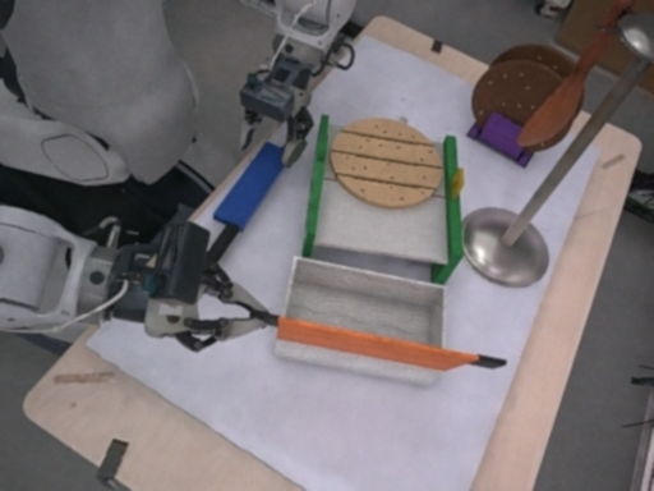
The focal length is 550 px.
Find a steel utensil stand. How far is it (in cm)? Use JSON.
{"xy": [488, 243], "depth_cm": 86.0}
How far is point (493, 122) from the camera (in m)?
0.952
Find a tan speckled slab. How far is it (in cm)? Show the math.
Location: (390, 152)
Edge pixels: (333, 141), (440, 158)
Size in pixels = sqrt((440 - 333)**2 + (158 - 141)**2) = 108 px
True size ~ 16.5 cm
Distance from the camera = focal length * true size / size in pixels = 550 * 16.5 / 108 = 84.0 cm
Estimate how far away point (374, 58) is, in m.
1.081
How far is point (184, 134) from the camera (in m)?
0.948
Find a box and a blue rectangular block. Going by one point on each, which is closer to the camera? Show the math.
Box: at (316, 331), depth ~ 58.1 cm
Blue rectangular block: at (245, 193), depth ~ 84.2 cm
Comparison: 58.1 < 84.2
Closer to the camera: box
